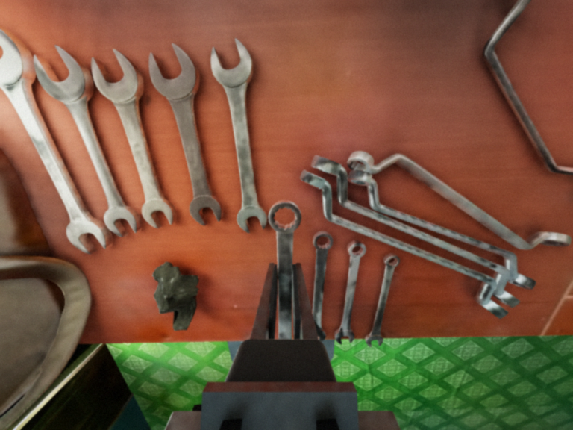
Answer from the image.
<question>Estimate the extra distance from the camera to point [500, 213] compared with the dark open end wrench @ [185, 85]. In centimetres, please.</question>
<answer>3.6 centimeters</answer>
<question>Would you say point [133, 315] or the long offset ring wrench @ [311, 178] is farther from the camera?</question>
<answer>Point [133, 315]</answer>
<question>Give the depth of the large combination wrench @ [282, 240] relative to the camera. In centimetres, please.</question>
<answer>13.0 centimeters</answer>
